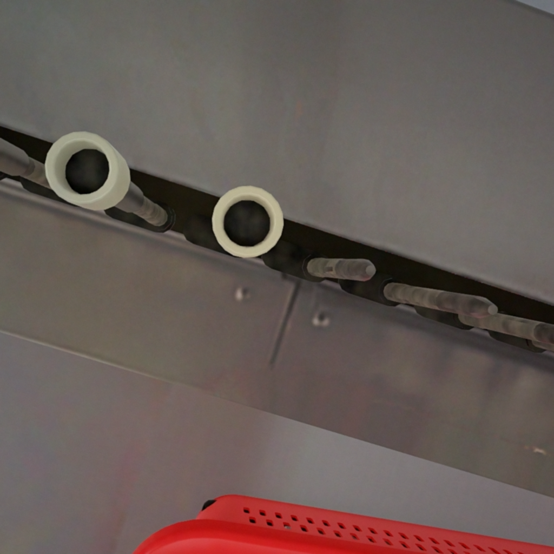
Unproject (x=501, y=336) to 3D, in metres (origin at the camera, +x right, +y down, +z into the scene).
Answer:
(0.145, 0.039, 0.388)

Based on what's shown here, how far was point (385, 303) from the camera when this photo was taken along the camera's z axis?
15.01 inches

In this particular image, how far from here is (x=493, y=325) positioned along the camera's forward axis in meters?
0.334

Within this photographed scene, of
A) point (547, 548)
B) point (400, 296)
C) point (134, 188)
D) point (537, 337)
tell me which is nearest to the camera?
point (134, 188)

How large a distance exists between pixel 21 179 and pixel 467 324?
0.291 metres

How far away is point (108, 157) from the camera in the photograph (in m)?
0.176

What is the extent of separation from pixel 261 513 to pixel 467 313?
0.338 meters

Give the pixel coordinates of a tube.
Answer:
(70, 158)

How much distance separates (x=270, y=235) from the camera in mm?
181

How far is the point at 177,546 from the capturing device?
0.350 metres

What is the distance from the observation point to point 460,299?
10.17 inches

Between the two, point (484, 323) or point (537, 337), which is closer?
point (537, 337)

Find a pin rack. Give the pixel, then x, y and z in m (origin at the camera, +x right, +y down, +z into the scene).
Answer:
(356, 283), at (0.051, 0.004, 0.380)

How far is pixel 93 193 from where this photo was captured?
0.578ft

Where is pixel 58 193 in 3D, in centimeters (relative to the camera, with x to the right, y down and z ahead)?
(-6.4, -2.4, 17.5)

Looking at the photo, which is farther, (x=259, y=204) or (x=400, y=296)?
(x=400, y=296)

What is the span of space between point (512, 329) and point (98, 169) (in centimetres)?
22.6

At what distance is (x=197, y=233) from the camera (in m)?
0.371
